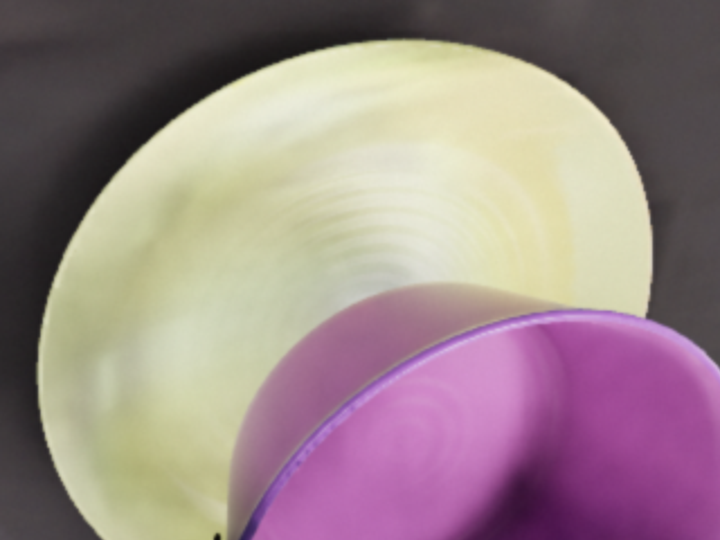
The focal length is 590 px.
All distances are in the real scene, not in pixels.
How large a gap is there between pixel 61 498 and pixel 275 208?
0.384ft

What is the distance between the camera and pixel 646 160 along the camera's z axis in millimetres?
220

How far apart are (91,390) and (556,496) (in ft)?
0.445

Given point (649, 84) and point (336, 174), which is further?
point (649, 84)

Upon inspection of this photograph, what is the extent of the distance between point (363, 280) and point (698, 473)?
0.304ft

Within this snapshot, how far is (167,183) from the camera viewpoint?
5.65 inches

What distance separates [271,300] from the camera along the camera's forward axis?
17.8 cm

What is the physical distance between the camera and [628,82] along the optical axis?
205 mm

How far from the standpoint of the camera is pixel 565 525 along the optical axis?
0.182m

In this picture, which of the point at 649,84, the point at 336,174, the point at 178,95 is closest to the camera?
the point at 178,95

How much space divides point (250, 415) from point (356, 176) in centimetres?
7.7

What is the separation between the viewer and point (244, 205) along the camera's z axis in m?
0.163

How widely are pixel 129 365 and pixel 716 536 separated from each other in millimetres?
150

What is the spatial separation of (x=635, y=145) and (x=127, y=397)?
0.601ft

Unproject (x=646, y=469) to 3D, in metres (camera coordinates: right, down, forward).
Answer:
(0.067, 0.049, 0.167)

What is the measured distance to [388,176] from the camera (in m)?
0.179

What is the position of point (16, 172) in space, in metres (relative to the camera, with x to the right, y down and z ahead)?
(-0.090, -0.026, 0.137)

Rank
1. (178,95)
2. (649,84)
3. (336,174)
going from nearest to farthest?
(178,95)
(336,174)
(649,84)

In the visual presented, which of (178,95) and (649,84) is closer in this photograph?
(178,95)

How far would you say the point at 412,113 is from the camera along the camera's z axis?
171 mm

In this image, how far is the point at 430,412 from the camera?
0.167 metres

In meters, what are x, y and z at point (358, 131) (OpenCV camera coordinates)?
(-0.003, -0.040, 0.168)
